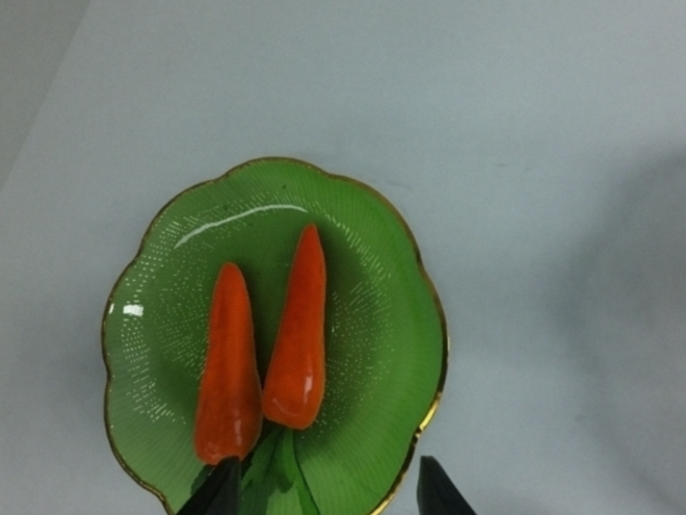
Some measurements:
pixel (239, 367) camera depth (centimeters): 16
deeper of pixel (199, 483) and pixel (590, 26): pixel (590, 26)
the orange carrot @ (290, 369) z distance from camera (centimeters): 14
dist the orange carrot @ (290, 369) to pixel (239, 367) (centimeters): 4
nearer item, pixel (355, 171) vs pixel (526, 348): pixel (526, 348)
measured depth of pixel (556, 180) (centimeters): 18
